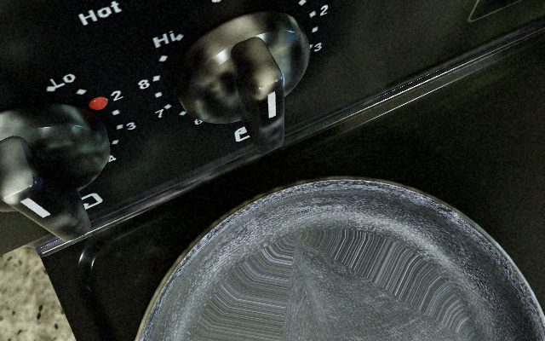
Is pixel (323, 30) at less than 31 cm from the camera?
Answer:
Yes.
Is pixel (418, 133) at less than 60 cm from the camera?
Answer:
Yes.
Is pixel (496, 321) at less than 71 cm from the camera?
Answer:
Yes.
Is pixel (330, 168) at less than 74 cm from the camera?
Answer:
Yes.
